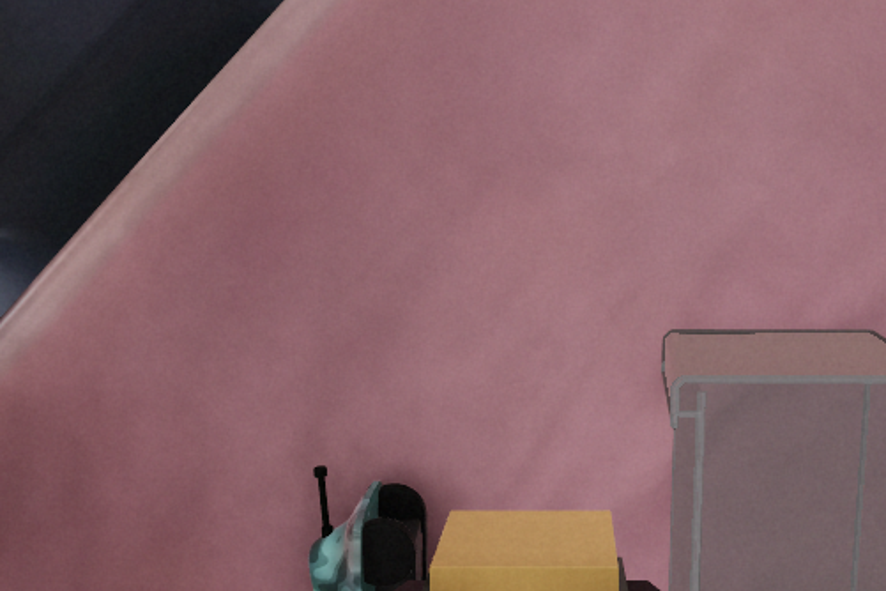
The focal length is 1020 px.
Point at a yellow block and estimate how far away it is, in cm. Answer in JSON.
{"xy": [565, 556], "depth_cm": 19.0}
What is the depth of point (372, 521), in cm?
30.1
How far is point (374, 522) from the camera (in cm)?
29.9
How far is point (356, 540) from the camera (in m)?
0.296
